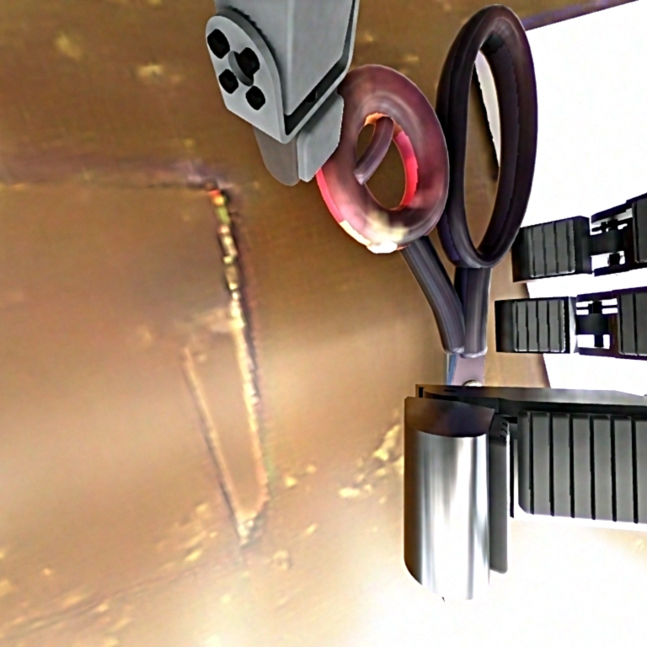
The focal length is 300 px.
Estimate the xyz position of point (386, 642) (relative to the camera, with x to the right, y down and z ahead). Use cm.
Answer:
(3.9, 19.8, 18.4)

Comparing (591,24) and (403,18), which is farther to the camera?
(591,24)

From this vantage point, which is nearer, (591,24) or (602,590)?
(591,24)

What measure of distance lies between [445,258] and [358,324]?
0.204 ft

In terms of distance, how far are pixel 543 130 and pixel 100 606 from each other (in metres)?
0.33

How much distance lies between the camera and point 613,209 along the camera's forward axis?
0.11m

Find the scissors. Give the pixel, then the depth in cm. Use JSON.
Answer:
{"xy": [441, 193], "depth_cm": 11.2}

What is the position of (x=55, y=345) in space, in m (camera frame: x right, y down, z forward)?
(-0.108, 0.009, 0.119)

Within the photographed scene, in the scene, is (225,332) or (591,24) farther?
(591,24)

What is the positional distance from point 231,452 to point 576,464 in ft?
0.43

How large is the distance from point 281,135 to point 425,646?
0.29 m

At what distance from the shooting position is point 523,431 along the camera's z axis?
0.198 feet

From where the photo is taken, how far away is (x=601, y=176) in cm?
18.1

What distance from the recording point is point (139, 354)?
12.7 cm

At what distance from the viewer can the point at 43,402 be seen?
0.12 metres

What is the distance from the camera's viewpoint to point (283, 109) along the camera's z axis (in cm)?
6.9

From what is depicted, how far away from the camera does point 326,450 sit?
0.516 ft

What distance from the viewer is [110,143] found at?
116 mm
